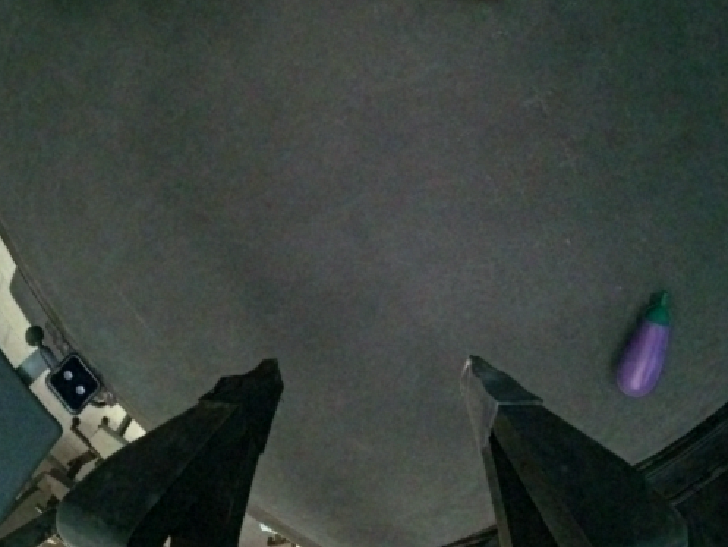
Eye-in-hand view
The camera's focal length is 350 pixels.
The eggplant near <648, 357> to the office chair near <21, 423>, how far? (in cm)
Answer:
126 centimetres
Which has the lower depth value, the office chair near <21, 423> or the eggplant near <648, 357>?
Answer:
the eggplant
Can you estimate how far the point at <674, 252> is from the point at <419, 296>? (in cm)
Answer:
19 centimetres
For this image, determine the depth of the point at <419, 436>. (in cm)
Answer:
26 centimetres
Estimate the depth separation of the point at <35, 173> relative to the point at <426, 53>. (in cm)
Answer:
4 centimetres
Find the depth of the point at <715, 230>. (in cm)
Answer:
17 centimetres
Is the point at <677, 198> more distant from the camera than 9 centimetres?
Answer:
yes
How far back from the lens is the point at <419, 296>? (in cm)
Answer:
21 centimetres
